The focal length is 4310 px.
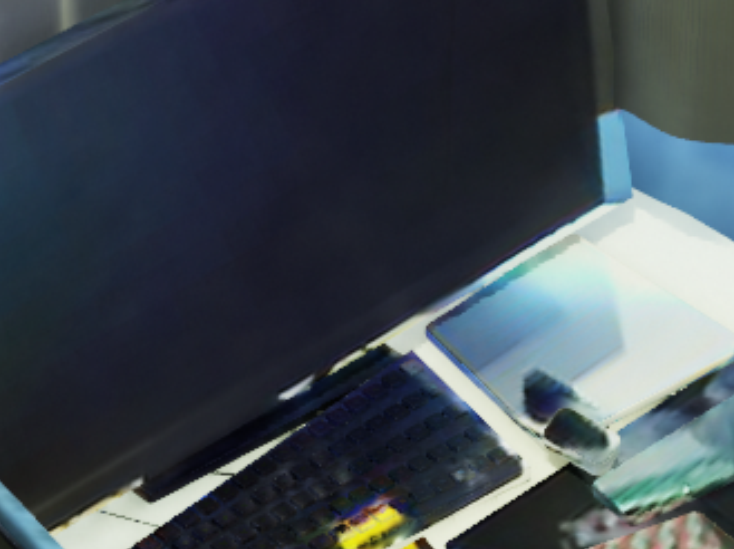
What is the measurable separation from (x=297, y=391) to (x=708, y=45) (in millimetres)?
403

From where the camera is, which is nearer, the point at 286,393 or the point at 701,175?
the point at 286,393

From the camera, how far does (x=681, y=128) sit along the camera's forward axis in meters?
3.270

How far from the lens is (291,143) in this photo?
3.043m

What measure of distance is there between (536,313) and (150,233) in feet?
1.387

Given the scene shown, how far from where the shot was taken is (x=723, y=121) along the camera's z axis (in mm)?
3247

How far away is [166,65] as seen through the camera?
2.910 m

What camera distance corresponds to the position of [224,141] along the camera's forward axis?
9.801 feet

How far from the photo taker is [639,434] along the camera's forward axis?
10.413ft

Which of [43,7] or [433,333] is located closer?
[43,7]

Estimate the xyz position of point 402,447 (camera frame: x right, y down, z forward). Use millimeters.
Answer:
(26, 126, 3128)

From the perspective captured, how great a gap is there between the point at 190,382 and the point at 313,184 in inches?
6.57

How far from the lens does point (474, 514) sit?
3.097 m

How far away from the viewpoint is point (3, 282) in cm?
287.7

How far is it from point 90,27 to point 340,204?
327mm

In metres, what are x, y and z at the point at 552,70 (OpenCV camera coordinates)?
(0.139, -0.154, 3.239)

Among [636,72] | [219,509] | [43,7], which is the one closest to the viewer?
[43,7]
